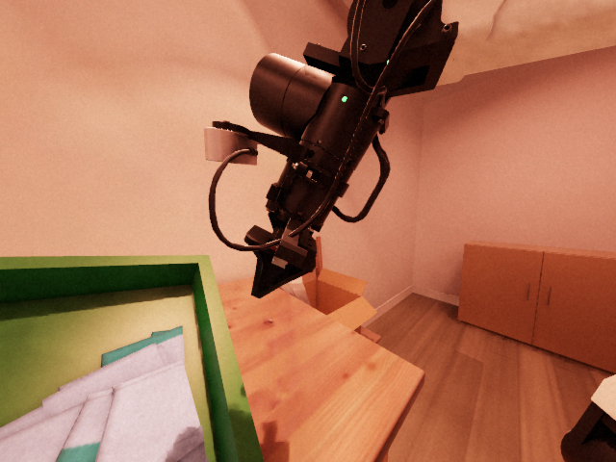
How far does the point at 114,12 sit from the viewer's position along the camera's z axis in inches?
22.08

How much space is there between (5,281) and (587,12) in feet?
1.807

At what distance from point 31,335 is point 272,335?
0.379m

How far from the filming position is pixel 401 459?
0.789 m

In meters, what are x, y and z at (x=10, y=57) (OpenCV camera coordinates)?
(-0.746, -0.435, 0.455)

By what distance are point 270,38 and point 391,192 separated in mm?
1552

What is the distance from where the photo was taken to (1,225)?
464 mm

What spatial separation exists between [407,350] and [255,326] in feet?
4.834

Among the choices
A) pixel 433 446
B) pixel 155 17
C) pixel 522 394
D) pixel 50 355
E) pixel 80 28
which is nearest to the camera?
pixel 50 355

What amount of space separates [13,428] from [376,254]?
1881 millimetres

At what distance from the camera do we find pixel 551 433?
892 millimetres

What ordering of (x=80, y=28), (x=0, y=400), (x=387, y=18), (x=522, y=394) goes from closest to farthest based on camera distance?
(x=387, y=18) → (x=0, y=400) → (x=80, y=28) → (x=522, y=394)

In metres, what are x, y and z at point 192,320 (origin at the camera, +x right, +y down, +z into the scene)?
(-0.196, 0.153, 0.309)

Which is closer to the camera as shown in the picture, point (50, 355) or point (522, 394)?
point (50, 355)

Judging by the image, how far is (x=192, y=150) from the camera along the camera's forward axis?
0.722m

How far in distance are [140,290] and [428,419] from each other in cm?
142.5

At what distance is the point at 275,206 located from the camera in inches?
6.25

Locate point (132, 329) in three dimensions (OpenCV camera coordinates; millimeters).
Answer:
(-254, 143, 263)

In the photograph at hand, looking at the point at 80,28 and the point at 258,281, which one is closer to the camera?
the point at 258,281

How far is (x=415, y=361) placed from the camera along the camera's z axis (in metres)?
1.324

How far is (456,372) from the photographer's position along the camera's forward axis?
123.9cm

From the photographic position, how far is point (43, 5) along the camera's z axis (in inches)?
18.90

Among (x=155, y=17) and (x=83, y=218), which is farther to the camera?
(x=155, y=17)
